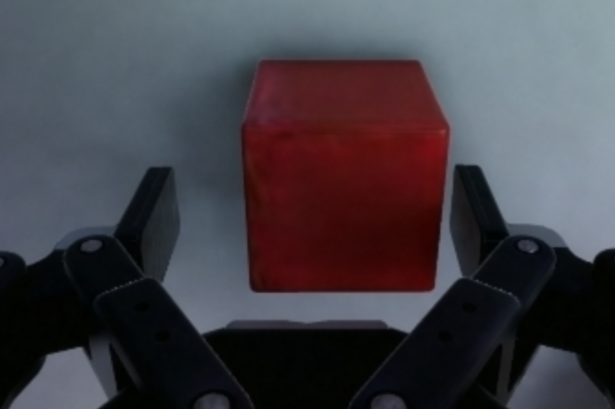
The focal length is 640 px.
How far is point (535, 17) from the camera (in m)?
0.19
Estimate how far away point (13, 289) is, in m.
0.13
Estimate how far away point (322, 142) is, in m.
0.15
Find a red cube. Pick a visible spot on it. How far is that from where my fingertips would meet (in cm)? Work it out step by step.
Where the fingertips would meet: at (315, 179), depth ≈ 19.0 cm
Red cube: at (379, 168), depth ≈ 15.4 cm
Ahead = object depth − fingertip depth = 15.4 − 19.0 = -3.6 cm
Right of the fingertips ≈ 1.6 cm
Down from the fingertips ≈ -0.5 cm
Straight-line distance = √(ahead² + right² + down²) = √((-3.6)² + 1.6² + (-0.5)²) = 4.0 cm
